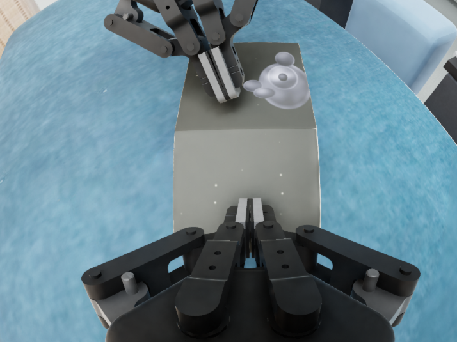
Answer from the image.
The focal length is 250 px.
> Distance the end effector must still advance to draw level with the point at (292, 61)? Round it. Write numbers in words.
three inches
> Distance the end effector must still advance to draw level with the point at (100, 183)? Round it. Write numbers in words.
four inches
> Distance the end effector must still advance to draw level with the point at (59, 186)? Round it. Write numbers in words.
four inches
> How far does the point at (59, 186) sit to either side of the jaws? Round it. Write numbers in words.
left by ten inches
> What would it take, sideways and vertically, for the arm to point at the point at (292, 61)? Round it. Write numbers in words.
right by one inch and up by four inches
